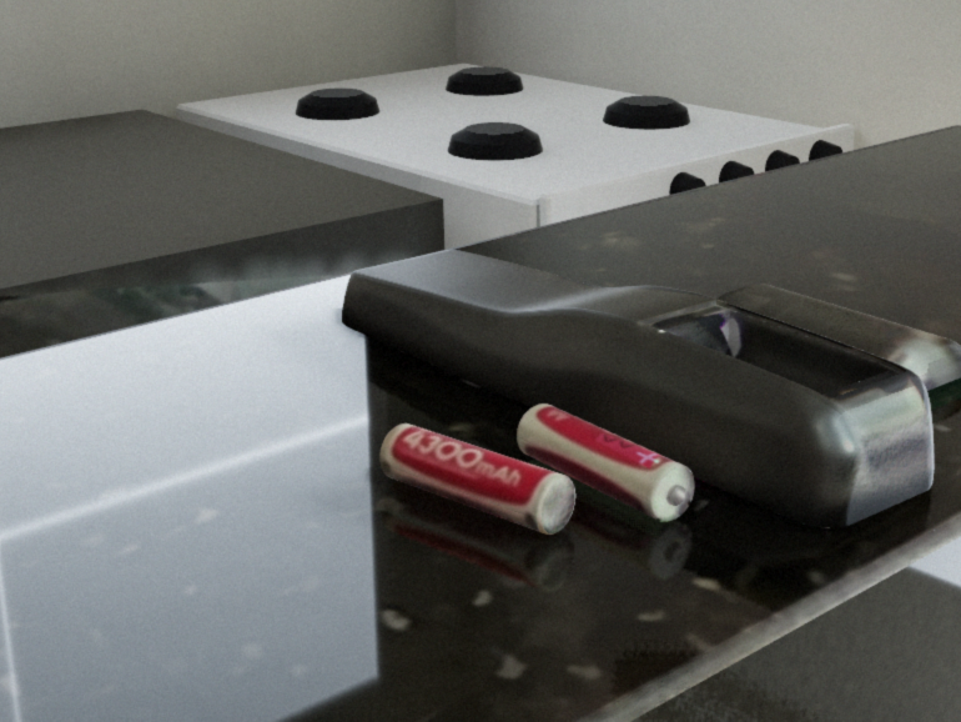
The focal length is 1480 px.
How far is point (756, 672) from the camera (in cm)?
30.3
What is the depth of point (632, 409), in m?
0.383
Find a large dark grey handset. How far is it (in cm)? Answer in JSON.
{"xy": [825, 397], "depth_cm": 34.2}
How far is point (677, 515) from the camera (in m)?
0.347
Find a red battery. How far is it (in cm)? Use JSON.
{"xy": [567, 449], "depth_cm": 36.3}
